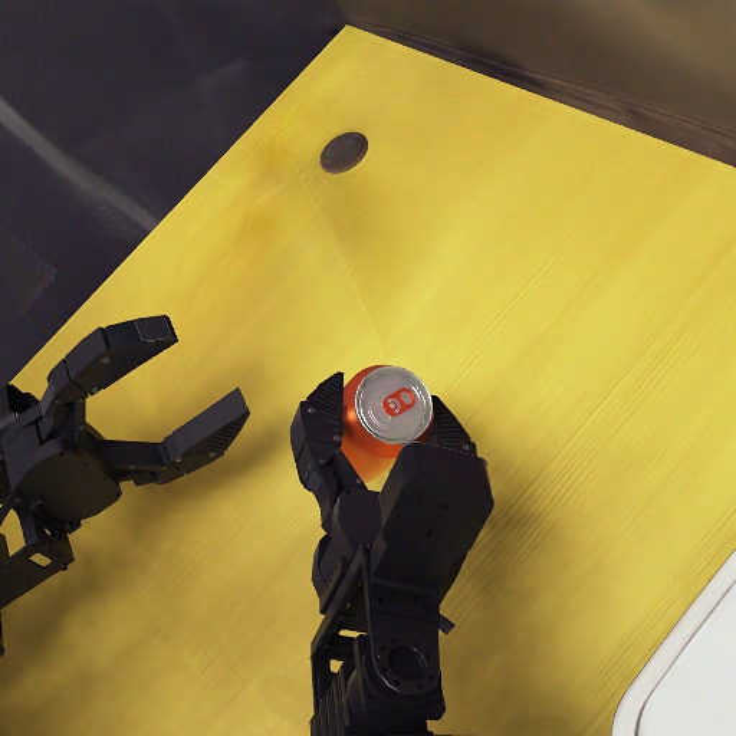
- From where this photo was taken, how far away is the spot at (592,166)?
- It's about 1.010 meters away.
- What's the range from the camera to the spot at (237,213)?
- I'd say 1.186 meters.
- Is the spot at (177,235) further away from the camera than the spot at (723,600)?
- yes
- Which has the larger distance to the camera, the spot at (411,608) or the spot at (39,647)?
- the spot at (39,647)
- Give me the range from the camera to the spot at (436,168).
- It's roughly 1.094 meters from the lens.
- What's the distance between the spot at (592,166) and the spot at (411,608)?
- 0.587 meters or so.
